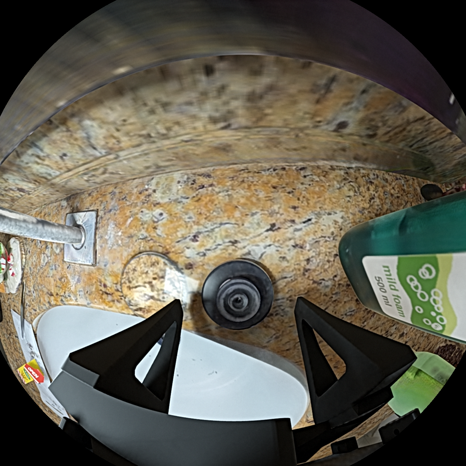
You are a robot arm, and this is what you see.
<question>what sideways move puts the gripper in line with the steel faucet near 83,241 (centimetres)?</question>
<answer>13.6 cm to the left</answer>
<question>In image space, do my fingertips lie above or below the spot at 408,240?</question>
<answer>Below</answer>
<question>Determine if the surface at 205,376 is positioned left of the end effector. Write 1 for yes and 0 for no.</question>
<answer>1</answer>
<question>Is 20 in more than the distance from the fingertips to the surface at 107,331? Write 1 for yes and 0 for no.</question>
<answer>1</answer>
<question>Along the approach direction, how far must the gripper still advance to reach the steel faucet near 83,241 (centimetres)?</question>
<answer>Approx. 2.7 cm</answer>
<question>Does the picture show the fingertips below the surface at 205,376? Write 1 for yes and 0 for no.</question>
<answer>0</answer>
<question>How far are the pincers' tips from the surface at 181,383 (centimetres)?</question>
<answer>Approx. 27.1 cm</answer>
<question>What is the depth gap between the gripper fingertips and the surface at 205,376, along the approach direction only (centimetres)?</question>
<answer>Approx. 4.9 cm</answer>
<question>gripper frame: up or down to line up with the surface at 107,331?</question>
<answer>Down</answer>
